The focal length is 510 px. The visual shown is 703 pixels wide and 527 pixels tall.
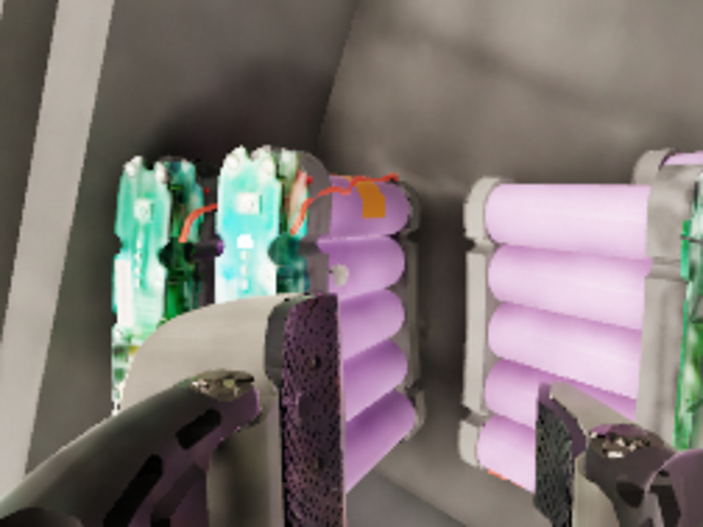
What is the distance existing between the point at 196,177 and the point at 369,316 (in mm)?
72

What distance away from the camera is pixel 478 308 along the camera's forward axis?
0.180 metres

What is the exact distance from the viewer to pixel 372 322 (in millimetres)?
191

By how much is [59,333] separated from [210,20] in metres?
0.105

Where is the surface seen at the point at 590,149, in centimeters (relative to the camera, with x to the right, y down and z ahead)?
(9.1, -4.3, 17.8)

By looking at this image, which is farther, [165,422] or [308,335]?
[308,335]

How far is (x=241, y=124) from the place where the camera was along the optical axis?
0.200 meters

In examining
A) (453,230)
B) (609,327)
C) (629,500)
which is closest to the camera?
(629,500)

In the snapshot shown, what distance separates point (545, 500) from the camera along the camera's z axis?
0.284 feet

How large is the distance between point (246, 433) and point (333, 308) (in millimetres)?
34

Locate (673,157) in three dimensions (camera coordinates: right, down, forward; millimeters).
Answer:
(102, -34, 144)

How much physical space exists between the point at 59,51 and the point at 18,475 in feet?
0.431

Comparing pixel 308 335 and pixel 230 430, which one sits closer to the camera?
pixel 230 430

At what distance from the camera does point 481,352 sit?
0.181 m

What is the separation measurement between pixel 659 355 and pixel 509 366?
6.3 cm

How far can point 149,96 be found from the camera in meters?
0.168

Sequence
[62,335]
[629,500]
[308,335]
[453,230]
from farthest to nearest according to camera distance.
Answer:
1. [453,230]
2. [62,335]
3. [308,335]
4. [629,500]

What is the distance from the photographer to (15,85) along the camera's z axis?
0.184 metres

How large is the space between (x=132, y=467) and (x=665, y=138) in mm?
185

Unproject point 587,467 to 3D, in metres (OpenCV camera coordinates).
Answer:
(0.029, 0.025, 0.057)

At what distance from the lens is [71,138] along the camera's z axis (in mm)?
163

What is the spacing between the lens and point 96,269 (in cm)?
17.9

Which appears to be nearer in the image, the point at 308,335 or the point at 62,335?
the point at 308,335
